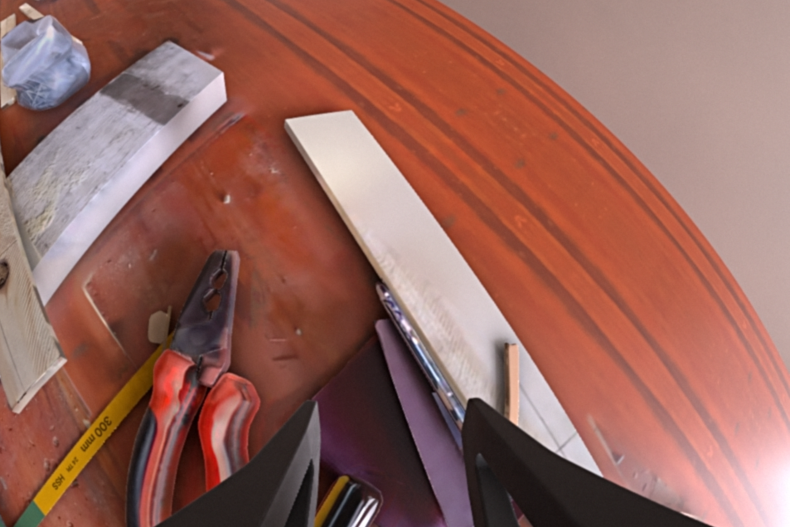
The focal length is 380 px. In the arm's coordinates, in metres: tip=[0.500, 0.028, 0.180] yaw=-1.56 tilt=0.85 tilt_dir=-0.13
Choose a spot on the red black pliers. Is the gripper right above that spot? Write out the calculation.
Red black pliers: pixel (231, 410)
Where the gripper would land: (345, 425)
Offset right in the image ≈ -0.059 m
Offset up in the image ≈ 0.004 m
Image right, in the arm's axes = (cos(yaw), sin(yaw)) = (cos(-1.56), sin(-1.56)) = (0.011, -1.000)
Image up, in the arm's axes = (-sin(yaw), cos(yaw)) = (1.000, 0.011)
Move = offset right × image right + offset up × image up = -0.059 × (0.011, -1.000) + 0.004 × (1.000, 0.011) = (0.003, 0.059) m
New position = tip + move = (0.500, 0.028) + (0.003, 0.059) = (0.503, 0.087) m
Length of the move = √(0.003² + 0.059²) = 0.059 m
Lined up (within 0.02 m)? 0.059 ≥ 0.02, so no
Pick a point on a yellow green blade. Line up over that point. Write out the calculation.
Yellow green blade: pixel (120, 411)
Where the gripper would land: (345, 425)
Offset right in the image ≈ -0.131 m
Offset up in the image ≈ -0.006 m (measured in the arm's xy plane; from this camera angle, the point appears above the landing spot)
Image right, in the arm's axes = (cos(yaw), sin(yaw)) = (cos(-1.56), sin(-1.56)) = (0.011, -1.000)
Image up, in the arm's axes = (-sin(yaw), cos(yaw)) = (1.000, 0.011)
Move = offset right × image right + offset up × image up = -0.131 × (0.011, -1.000) + (-0.006) × (1.000, 0.011) = (-0.007, 0.131) m
New position = tip + move = (0.500, 0.028) + (-0.007, 0.131) = (0.493, 0.159) m
Length of the move = √((-0.007)² + 0.131²) = 0.131 m
Lined up before the move (within 0.02 m)? 0.131 ≥ 0.02, so no
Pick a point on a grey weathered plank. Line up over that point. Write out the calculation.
Grey weathered plank: pixel (50, 206)
Where the gripper would land: (345, 425)
Offset right in the image ≈ -0.206 m
Offset up in the image ≈ 0.110 m
Image right, in the arm's axes = (cos(yaw), sin(yaw)) = (cos(-1.56), sin(-1.56)) = (0.011, -1.000)
Image up, in the arm's axes = (-sin(yaw), cos(yaw)) = (1.000, 0.011)
Move = offset right × image right + offset up × image up = -0.206 × (0.011, -1.000) + 0.110 × (1.000, 0.011) = (0.108, 0.207) m
New position = tip + move = (0.500, 0.028) + (0.108, 0.207) = (0.608, 0.235) m
Length of the move = √(0.108² + 0.207²) = 0.233 m
Lined up before the move (within 0.02 m)? 0.233 ≥ 0.02, so no
